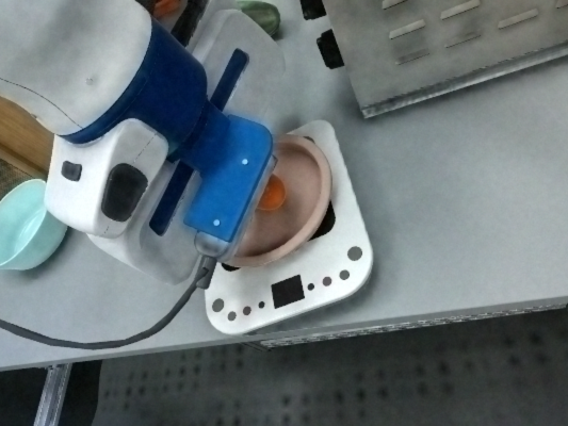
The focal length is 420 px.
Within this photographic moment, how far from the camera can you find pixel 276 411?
121.3 cm

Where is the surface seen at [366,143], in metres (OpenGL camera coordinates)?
(0.081, 0.068, -0.414)

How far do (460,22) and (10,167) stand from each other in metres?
0.602

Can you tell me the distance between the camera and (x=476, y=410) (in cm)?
99.5

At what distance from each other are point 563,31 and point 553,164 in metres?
0.108

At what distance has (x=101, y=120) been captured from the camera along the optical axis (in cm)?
22.2

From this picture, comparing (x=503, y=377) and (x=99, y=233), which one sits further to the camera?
(x=503, y=377)

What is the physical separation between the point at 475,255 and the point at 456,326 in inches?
34.69

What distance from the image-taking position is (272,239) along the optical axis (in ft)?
1.197

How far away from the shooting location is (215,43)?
0.932ft

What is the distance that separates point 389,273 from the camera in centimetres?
34.2

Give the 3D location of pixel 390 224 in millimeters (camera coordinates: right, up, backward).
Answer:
(91, -10, -362)

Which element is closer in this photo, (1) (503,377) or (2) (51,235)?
(2) (51,235)

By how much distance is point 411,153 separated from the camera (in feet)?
1.261

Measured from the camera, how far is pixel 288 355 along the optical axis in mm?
1276

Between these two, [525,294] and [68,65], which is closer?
[68,65]

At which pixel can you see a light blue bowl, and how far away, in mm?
(28, 229), 609 mm

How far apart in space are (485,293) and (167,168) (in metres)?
0.237
